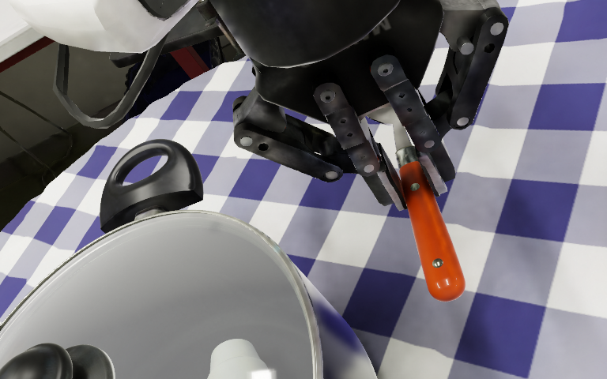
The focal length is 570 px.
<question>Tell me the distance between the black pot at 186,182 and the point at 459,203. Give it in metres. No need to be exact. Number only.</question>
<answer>0.19</answer>
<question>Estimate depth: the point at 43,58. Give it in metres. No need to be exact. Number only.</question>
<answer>1.96</answer>
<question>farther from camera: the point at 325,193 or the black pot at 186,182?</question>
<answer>point at 325,193</answer>
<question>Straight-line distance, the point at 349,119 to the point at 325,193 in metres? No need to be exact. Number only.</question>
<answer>0.21</answer>
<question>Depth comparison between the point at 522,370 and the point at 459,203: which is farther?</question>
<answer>point at 459,203</answer>
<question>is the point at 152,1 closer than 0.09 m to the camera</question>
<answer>no</answer>
